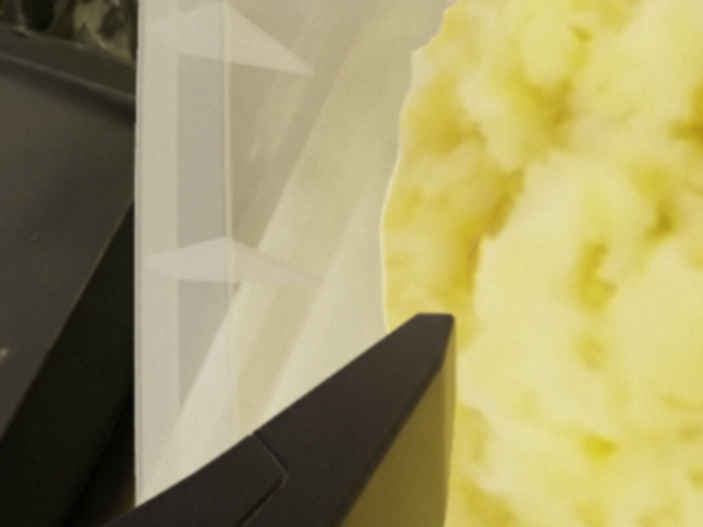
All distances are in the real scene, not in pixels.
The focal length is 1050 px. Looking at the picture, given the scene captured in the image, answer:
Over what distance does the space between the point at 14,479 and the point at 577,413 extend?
0.950ft

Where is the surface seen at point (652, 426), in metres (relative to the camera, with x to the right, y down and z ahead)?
(0.055, 0.030, 0.190)

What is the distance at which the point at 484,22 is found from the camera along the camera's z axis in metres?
0.257

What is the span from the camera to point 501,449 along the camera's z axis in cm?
21.1

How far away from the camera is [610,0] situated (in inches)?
8.80

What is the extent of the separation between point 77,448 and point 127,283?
0.224 feet

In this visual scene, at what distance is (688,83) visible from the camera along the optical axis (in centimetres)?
19.6

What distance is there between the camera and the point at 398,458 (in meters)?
0.082

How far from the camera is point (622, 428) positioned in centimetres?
19.1

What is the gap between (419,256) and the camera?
0.238m

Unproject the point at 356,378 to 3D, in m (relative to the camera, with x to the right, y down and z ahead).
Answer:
(0.001, 0.010, 0.092)

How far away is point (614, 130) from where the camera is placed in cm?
21.6

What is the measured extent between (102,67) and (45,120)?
0.067m

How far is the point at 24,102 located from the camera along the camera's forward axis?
1.778ft

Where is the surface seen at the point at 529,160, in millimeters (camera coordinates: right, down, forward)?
(41, -24, 239)

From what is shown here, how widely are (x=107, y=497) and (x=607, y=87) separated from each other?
32.2cm
